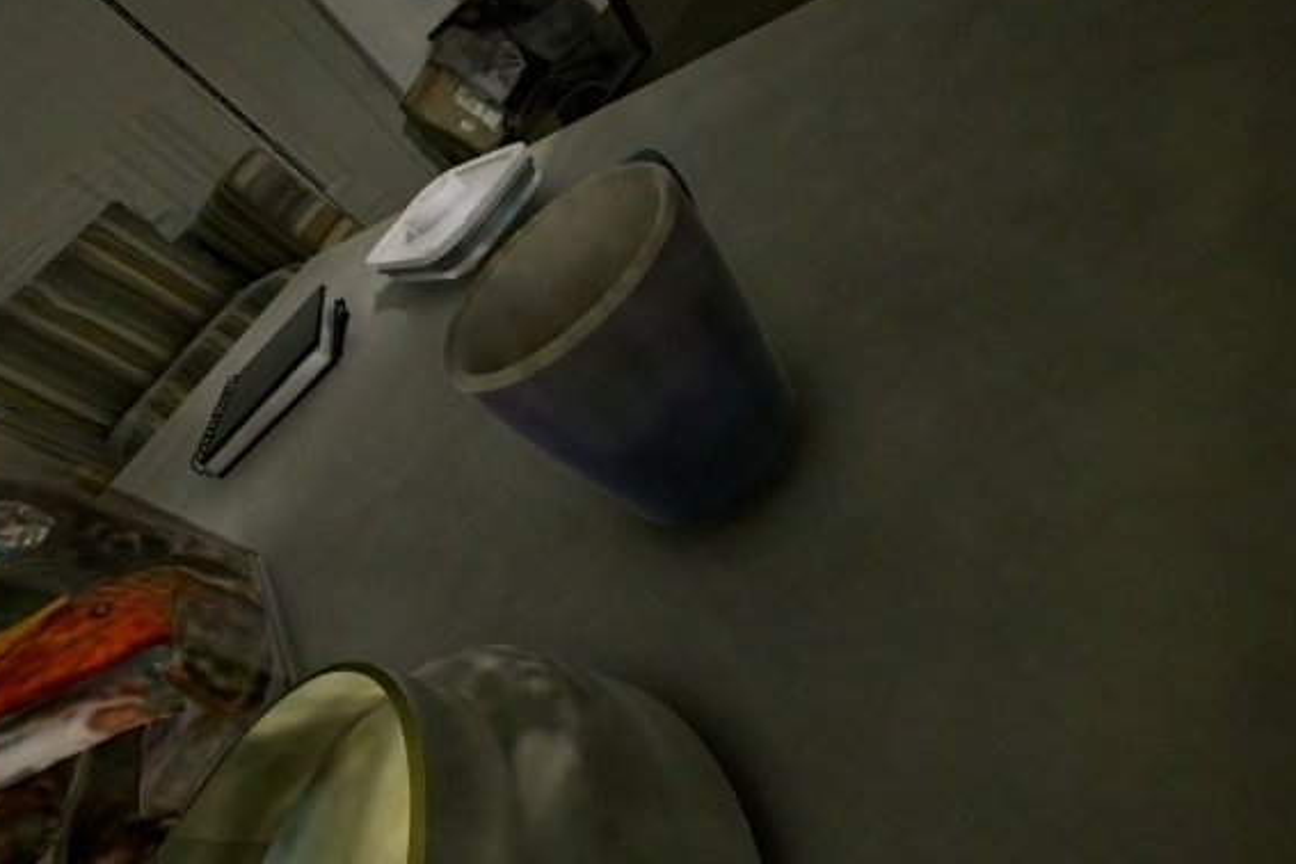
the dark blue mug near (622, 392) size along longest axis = 8 centimeters.
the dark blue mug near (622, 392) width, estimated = 5 centimeters.
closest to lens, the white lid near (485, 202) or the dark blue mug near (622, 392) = The dark blue mug.
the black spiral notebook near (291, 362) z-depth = 42 centimeters.
